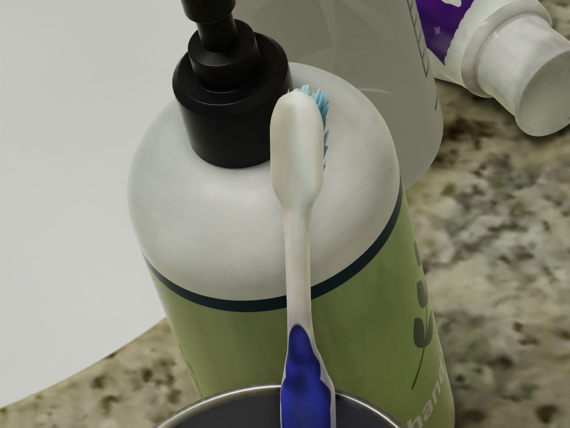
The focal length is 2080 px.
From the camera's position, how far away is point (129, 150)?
82.9cm

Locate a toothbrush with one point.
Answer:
(309, 383)

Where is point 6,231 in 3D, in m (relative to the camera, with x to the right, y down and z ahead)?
(-0.112, 0.007, 0.840)

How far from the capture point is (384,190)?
49.0 centimetres

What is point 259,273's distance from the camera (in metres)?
0.481

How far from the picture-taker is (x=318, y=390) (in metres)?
0.447

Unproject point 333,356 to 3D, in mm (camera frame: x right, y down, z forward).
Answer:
(12, 35, 508)

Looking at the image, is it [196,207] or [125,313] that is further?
[125,313]

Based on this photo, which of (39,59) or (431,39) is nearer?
(431,39)

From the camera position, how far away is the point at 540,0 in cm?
68.2

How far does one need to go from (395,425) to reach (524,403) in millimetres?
139

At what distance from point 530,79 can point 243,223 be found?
0.167 metres

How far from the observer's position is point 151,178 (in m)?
0.492

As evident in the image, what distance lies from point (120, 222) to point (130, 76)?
64 millimetres

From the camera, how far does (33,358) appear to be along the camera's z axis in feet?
2.636

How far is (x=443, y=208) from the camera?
2.074 feet

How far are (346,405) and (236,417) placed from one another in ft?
0.089

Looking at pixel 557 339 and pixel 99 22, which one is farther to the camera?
pixel 99 22
